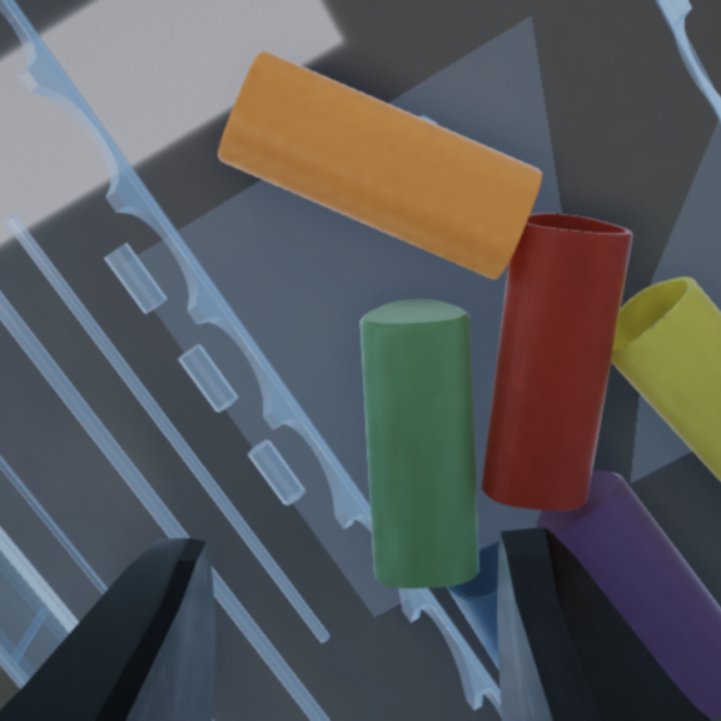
<question>will need to grip the orange cap at (304, 135), how wide is it
Tell me briefly.</question>
<answer>Somewhere near 12mm.</answer>
<question>If you measured the orange cap at (304, 135) with a tape, what would you get along its longest side? Tell me briefly.</question>
<answer>Around 32mm long.</answer>
<question>What's the green cap at (443, 503)'s width? Answer in a sentence.</question>
<answer>That'd be about 12mm.</answer>
<question>Estimate the camera's range to the green cap at (443, 503). Answer in a sentence.</question>
<answer>It's 118mm away.</answer>
